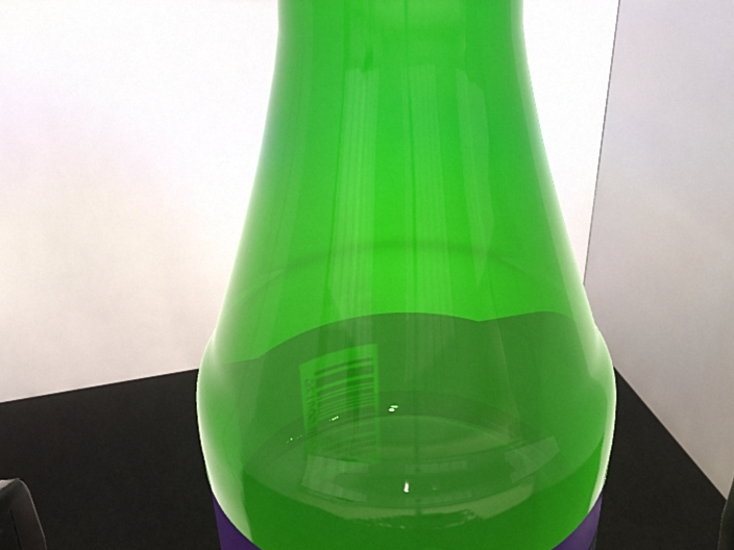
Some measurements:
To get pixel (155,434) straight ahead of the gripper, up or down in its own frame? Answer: Down.
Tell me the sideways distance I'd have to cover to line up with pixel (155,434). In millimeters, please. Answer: Left 96 mm.
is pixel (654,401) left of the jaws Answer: No.
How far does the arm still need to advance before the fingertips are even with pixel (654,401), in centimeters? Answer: Around 23.4 cm.
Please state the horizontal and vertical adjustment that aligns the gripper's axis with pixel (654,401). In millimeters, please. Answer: Right 129 mm, down 97 mm.
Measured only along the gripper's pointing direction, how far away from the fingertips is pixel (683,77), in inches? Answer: Around 8.6 in.
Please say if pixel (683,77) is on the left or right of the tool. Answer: Right.
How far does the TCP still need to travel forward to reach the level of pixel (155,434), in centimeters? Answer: Around 21.3 cm.
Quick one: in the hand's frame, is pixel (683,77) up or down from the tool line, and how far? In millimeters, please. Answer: Up 49 mm.
